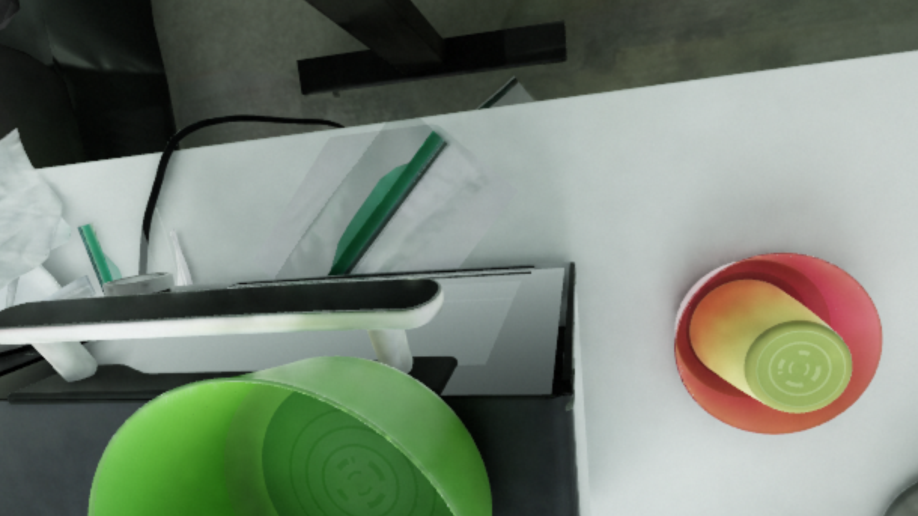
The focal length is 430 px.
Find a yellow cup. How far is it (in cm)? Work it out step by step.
Location: (786, 360)
Opposite edges: (702, 299), (839, 394)
Size in the image = sqrt((839 - 702)^2 + (394 - 299)^2) = 167 px
Real size ≈ 10.0 cm
Depth = focal length * real size / size in the image = 430 * 10.0 / 167 = 25.7 cm
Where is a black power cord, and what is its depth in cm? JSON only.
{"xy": [199, 124], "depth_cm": 39.1}
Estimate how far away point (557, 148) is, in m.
0.325
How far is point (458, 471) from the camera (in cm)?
11.8
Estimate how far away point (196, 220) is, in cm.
39.2
